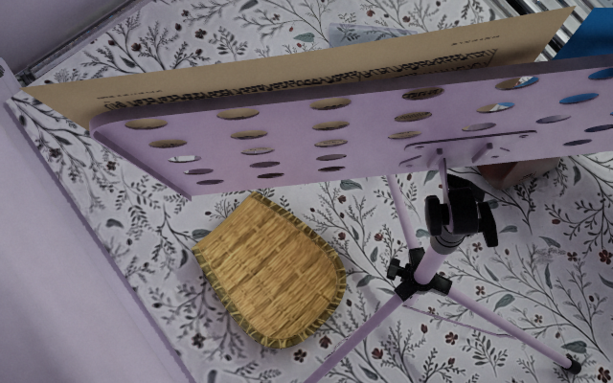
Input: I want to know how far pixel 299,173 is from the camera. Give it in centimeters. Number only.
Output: 50.7
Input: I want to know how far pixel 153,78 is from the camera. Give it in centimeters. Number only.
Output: 27.6
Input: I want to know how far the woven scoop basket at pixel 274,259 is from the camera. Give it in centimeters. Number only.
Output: 102.2
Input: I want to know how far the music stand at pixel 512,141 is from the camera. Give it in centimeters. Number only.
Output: 45.9
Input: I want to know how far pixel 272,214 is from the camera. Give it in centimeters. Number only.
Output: 102.1
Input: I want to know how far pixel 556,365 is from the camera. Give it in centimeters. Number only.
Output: 96.9
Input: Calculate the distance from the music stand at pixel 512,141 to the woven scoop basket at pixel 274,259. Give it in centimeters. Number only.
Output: 60.6
